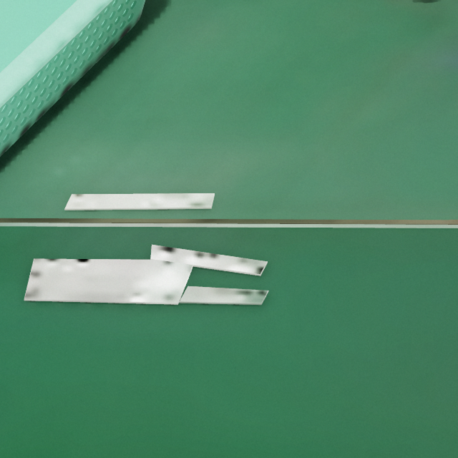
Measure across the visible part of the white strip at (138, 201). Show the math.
Actual size ≈ 9.6 cm
Edge pixels: (68, 202), (213, 201)
Size in the image = √((213 - 68)² + (202 - 201)²) = 145 px
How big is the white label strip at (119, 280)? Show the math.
Actual size ≈ 10.1 cm
Edge pixels: (29, 278), (186, 282)
Size in the image = √((186 - 29)² + (282 - 278)²) = 157 px
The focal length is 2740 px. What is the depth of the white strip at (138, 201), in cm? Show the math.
Depth = focal length · actual size / size in the image = 2740 · 9.6 / 145 = 181.4 cm
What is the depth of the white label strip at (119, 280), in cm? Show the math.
Depth = focal length · actual size / size in the image = 2740 · 10.1 / 157 = 176.3 cm
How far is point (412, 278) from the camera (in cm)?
176.7
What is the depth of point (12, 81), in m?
1.756
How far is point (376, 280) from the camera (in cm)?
176.5
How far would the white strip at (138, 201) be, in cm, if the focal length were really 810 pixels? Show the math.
Depth = focal length · actual size / size in the image = 810 · 9.6 / 145 = 53.6 cm
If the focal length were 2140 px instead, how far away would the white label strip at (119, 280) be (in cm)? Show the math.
Depth = focal length · actual size / size in the image = 2140 · 10.1 / 157 = 137.7 cm
